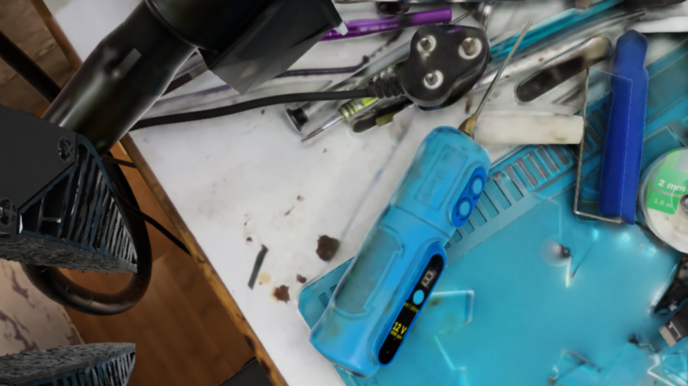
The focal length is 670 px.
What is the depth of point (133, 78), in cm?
25.2
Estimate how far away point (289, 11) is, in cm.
24.7
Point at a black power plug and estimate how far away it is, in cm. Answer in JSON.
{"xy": [453, 56], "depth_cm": 32.5}
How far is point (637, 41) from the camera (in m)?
0.329
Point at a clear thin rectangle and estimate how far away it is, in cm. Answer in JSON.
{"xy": [599, 123], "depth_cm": 32.9}
